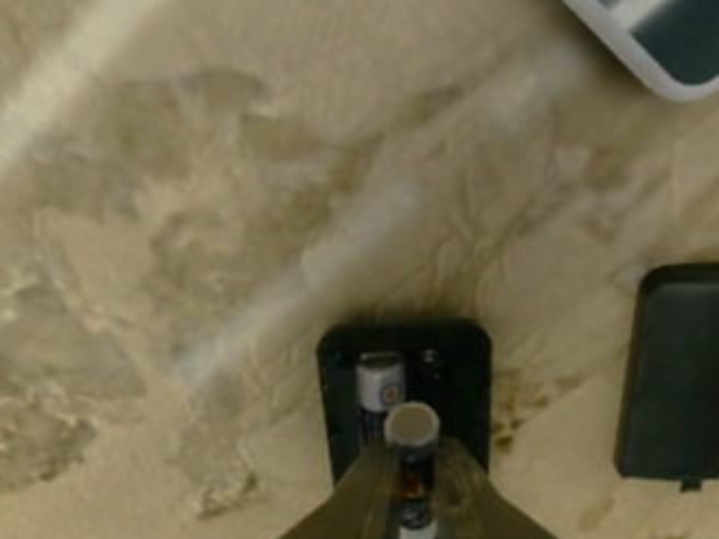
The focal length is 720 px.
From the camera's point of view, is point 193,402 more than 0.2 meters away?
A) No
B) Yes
A) No
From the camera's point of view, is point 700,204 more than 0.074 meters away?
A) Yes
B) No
A) Yes
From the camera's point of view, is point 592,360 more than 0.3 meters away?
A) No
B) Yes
A) No
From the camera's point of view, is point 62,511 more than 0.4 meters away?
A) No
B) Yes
A) No
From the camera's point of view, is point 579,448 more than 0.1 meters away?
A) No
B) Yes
B) Yes
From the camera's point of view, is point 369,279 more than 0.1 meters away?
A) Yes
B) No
A) Yes
